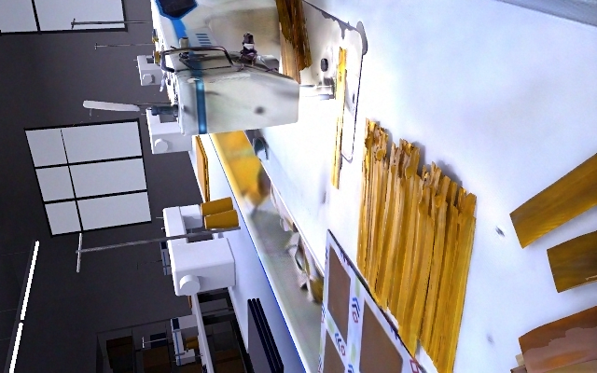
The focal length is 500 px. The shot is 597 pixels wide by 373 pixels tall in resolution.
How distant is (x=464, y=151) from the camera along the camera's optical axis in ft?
1.550

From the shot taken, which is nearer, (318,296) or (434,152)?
(434,152)

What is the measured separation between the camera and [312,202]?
0.929 metres

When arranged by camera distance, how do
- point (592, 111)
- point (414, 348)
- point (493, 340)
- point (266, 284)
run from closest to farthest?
point (592, 111) → point (493, 340) → point (414, 348) → point (266, 284)

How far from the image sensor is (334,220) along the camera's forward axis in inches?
32.73

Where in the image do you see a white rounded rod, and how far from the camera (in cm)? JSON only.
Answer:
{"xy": [121, 106], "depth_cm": 66.6}

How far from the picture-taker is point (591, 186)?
334 mm

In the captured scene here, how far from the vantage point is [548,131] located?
0.372m

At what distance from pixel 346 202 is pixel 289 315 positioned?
1.807 feet

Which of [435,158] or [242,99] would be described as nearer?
[435,158]

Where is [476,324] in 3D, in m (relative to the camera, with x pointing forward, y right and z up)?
(0.488, 0.174, -0.135)

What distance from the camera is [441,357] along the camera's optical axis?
55.2 centimetres

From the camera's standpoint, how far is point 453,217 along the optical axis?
490 mm

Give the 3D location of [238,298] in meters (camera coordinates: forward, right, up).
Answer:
(1.989, -0.240, -0.449)

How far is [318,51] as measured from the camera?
2.638ft

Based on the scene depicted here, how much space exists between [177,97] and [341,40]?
245 mm

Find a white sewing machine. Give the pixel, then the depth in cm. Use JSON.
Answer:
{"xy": [200, 76], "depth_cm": 65.1}

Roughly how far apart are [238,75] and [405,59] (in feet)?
0.743

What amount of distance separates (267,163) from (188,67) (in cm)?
58.1
